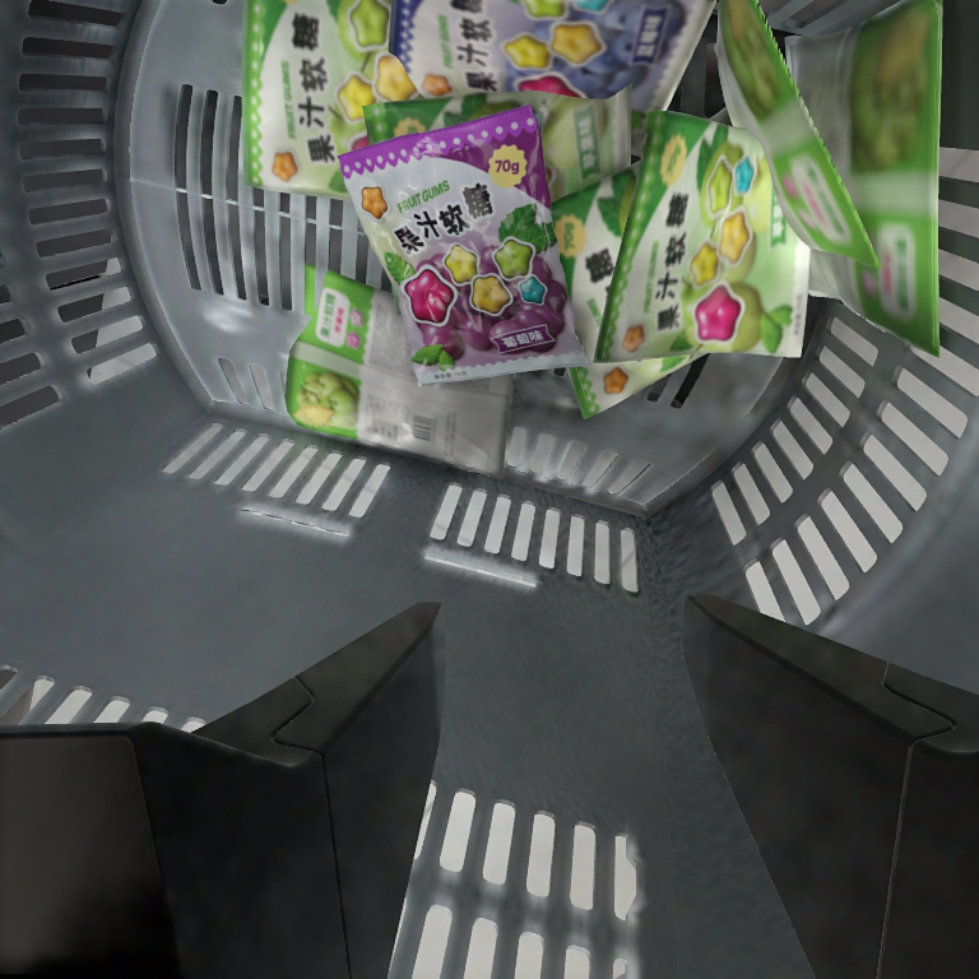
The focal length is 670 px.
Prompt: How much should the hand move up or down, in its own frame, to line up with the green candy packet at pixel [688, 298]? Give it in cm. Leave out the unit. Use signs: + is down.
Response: -5.5

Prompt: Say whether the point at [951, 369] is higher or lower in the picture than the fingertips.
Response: higher

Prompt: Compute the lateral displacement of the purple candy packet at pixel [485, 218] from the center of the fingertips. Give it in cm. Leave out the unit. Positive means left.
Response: +2.0

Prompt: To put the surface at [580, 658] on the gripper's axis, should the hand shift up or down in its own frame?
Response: down

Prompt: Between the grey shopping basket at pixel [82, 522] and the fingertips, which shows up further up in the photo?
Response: the grey shopping basket at pixel [82, 522]

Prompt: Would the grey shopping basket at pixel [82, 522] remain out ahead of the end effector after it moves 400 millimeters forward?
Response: no

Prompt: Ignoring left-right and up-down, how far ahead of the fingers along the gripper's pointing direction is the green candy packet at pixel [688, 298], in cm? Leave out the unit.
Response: 24.0

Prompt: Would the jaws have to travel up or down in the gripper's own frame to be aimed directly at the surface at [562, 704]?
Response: down

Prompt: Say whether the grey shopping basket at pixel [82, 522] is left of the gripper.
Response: yes

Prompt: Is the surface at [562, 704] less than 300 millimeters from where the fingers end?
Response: yes

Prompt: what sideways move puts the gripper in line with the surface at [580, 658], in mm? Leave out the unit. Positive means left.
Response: -29

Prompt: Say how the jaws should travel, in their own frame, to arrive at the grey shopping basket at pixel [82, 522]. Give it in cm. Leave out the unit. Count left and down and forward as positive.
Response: +22.7, +5.6, +22.4

